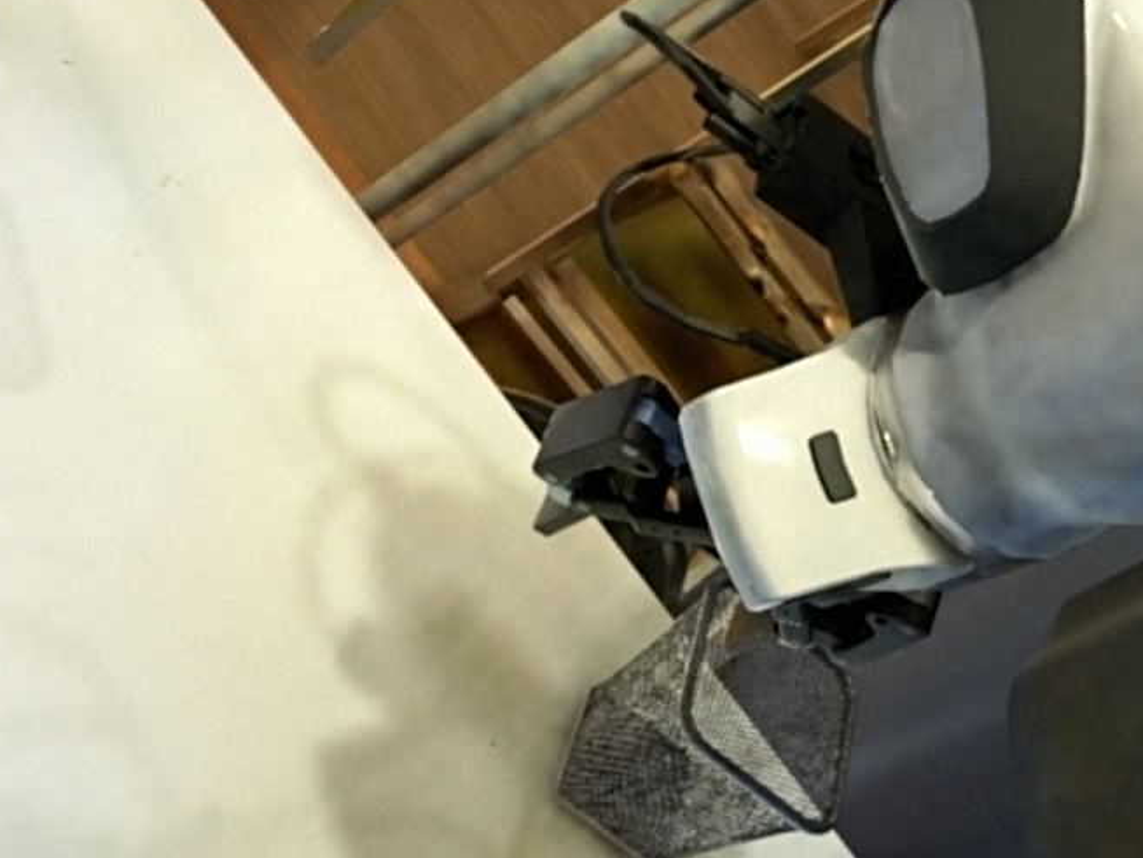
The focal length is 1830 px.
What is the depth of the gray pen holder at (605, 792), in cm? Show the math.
True size: about 13.1 cm
Edges: (619, 669), (831, 829)
Size in the image = sqrt((831 - 619)^2 + (829 - 669)^2) = 266 px
Depth = focal length * true size / size in the image = 1830 * 13.1 / 266 = 90.1 cm
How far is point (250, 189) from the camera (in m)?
0.911
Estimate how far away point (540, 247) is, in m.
2.068
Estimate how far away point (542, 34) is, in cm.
249.7
